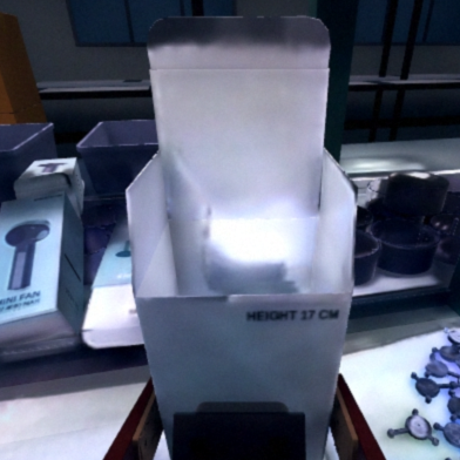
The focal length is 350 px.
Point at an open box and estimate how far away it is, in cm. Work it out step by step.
Location: (242, 303)
Endpoints: (131, 276), (354, 276)
Apparent span = 354 − 131 = 223 px
Actual span ≈ 7.2 cm
Distance = focal length × actual span ÷ apparent span = 350 × 7.2 ÷ 223 = 11.3 cm
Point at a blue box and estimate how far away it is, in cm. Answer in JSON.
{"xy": [48, 293], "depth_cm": 31.7}
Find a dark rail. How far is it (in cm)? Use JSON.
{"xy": [27, 359], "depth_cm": 31.9}
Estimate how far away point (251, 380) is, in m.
0.132
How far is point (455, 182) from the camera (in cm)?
66.8
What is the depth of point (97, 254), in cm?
44.6
